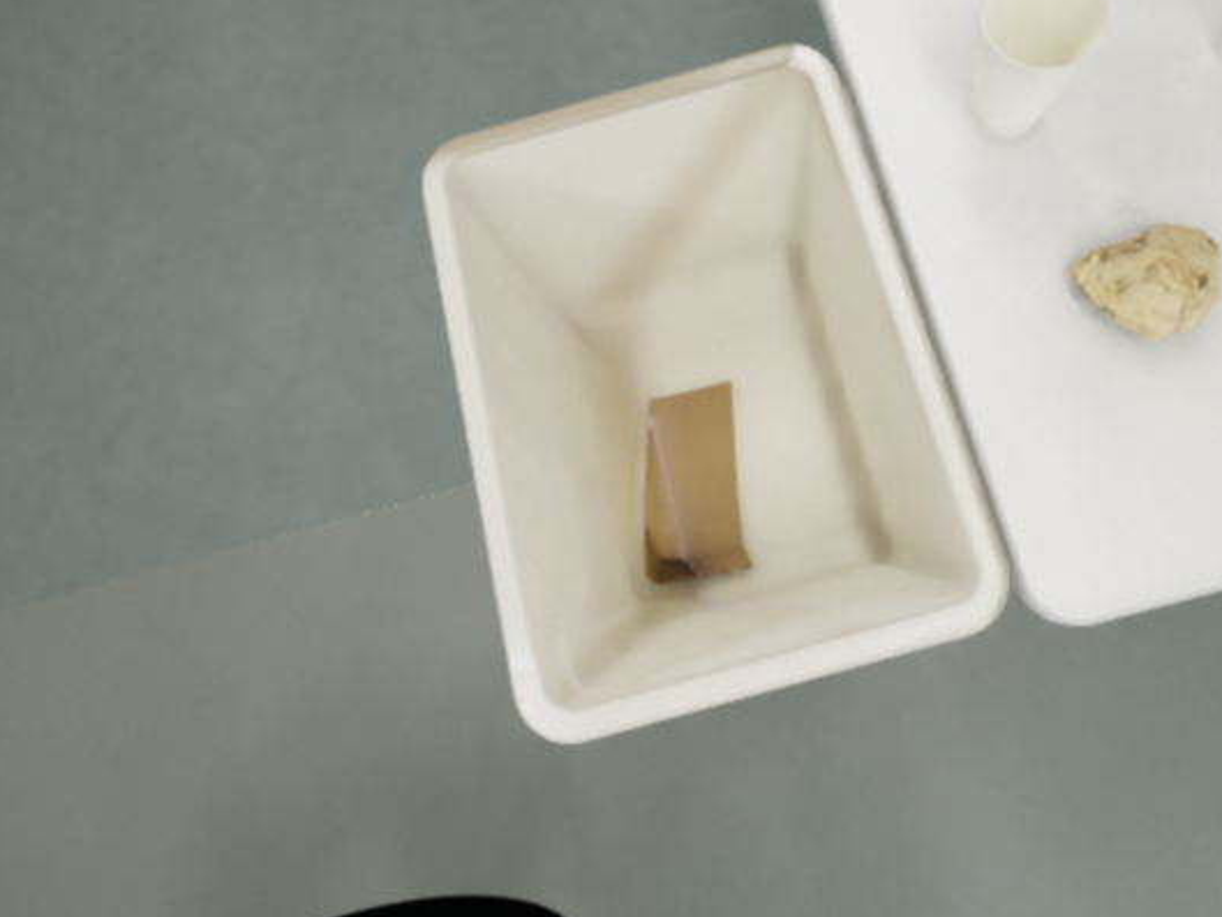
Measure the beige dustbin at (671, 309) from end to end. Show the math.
True size ~ 44.7 cm
Edges: (612, 92), (776, 688)
Size in pixels = sqrt((776 - 612)**2 + (688 - 92)**2) = 618 px
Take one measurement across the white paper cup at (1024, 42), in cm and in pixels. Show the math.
True size ~ 7.3 cm
Edges: (979, 3), (1067, 80)
Size in pixels = sqrt((1067 - 979)**2 + (80 - 3)**2) = 117 px
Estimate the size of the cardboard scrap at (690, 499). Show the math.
True size ~ 19.2 cm
Edges: (678, 392), (699, 576)
Size in pixels = sqrt((699 - 678)**2 + (576 - 392)**2) = 185 px
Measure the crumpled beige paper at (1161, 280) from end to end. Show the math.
True size ~ 8.3 cm
Edges: (1101, 307), (1219, 255)
Size in pixels = sqrt((1219 - 1101)**2 + (307 - 255)**2) = 129 px
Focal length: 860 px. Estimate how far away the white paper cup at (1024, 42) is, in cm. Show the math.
Distance = focal length * true size / size in pixels = 860 * 7.3 / 117 = 53.7 cm
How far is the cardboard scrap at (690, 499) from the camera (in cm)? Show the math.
Distance = focal length * true size / size in pixels = 860 * 19.2 / 185 = 89.3 cm
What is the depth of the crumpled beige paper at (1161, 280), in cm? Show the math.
Distance = focal length * true size / size in pixels = 860 * 8.3 / 129 = 55.3 cm
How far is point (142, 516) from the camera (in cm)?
139.4
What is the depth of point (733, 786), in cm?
121.6
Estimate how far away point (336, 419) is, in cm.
140.9
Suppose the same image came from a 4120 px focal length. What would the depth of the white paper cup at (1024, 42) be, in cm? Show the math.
Distance = focal length * true size / size in pixels = 4120 * 7.3 / 117 = 257.1 cm
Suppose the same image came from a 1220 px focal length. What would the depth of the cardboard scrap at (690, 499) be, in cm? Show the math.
Distance = focal length * true size / size in pixels = 1220 * 19.2 / 185 = 126.6 cm
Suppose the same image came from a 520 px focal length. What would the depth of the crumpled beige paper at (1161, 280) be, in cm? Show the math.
Distance = focal length * true size / size in pixels = 520 * 8.3 / 129 = 33.5 cm
